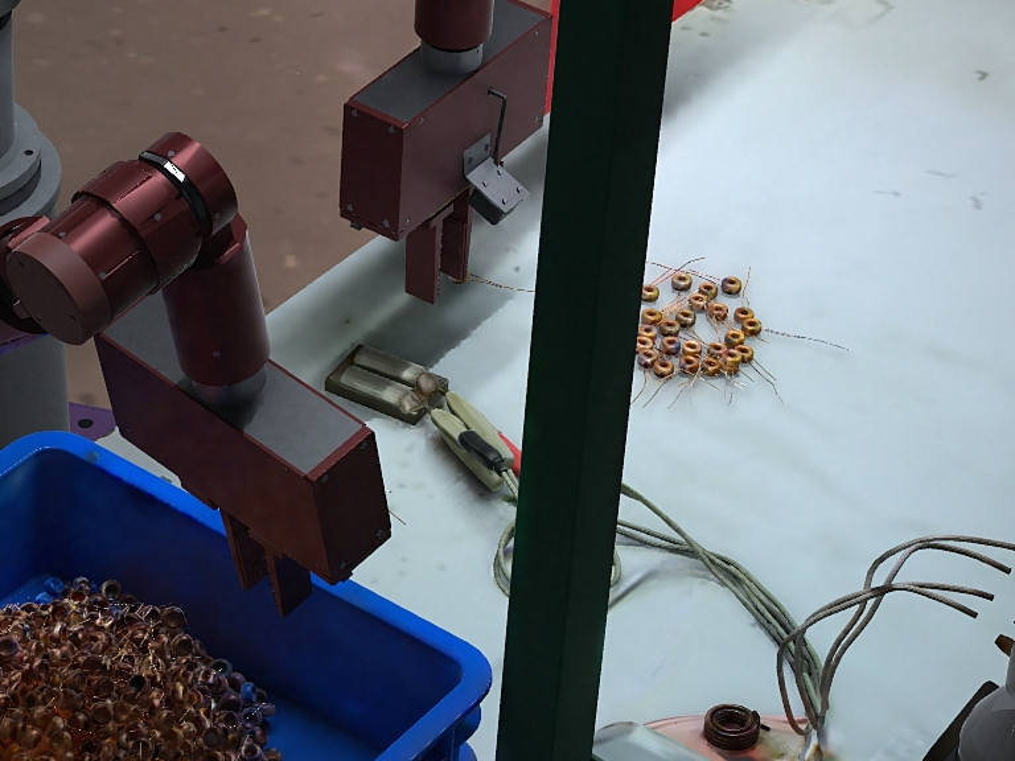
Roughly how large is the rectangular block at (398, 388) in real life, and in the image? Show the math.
Real span ≈ 6.7 cm
Endpoints: (338, 364), (436, 403)
Apparent span = √((436 - 338)² + (403 - 364)²) = 105 px
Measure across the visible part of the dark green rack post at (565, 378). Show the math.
Real span ≈ 5.2 cm
Endpoints: (527, 375), (631, 384)
Apparent span = √((631 - 527)² + (384 - 375)²) = 104 px
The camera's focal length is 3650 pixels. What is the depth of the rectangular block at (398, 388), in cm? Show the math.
Depth = focal length · real span / apparent span = 3650 · 6.7 / 105 = 232.9 cm
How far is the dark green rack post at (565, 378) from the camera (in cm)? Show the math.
Depth = focal length · real span / apparent span = 3650 · 5.2 / 104 = 182.5 cm
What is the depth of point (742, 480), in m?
2.230
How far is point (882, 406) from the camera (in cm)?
229.6
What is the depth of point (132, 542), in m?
2.065
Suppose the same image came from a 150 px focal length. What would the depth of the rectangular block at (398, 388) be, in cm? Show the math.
Depth = focal length · real span / apparent span = 150 · 6.7 / 105 = 9.6 cm
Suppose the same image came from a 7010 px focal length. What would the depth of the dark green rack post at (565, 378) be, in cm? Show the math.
Depth = focal length · real span / apparent span = 7010 · 5.2 / 104 = 350.5 cm
